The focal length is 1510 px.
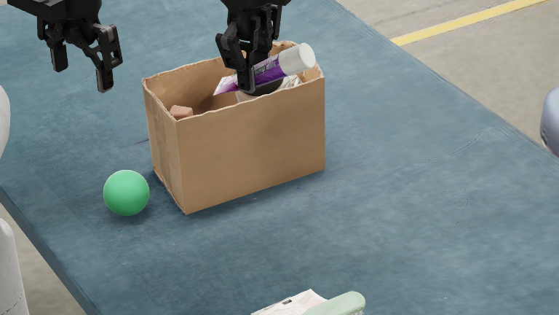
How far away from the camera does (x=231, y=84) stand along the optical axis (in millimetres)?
1945

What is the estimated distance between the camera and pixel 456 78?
387.5 cm

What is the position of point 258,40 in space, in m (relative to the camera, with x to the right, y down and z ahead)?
(-0.028, -0.150, 1.940)

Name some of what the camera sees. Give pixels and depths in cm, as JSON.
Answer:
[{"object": "purple tube", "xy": [266, 68], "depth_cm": 190.6}, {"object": "cardboard box", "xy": [227, 147], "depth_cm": 208.7}, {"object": "green ball", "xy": [117, 190], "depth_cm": 208.1}]

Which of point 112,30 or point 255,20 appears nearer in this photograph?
point 255,20

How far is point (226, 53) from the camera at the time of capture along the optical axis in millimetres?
1866

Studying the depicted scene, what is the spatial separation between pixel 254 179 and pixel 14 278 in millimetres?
506

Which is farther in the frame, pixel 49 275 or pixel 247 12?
pixel 49 275

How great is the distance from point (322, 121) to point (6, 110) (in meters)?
0.577

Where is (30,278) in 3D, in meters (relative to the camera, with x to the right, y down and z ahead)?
(-0.537, 0.260, 3.260)

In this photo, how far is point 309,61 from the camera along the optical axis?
1.886 meters

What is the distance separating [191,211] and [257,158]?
0.386ft

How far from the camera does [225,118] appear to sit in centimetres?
205.9

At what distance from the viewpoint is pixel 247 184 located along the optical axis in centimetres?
213.9

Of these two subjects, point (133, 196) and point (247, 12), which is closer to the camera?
point (247, 12)

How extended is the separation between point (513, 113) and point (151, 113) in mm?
1769

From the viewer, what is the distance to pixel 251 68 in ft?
6.251

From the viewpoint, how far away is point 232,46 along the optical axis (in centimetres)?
184.6
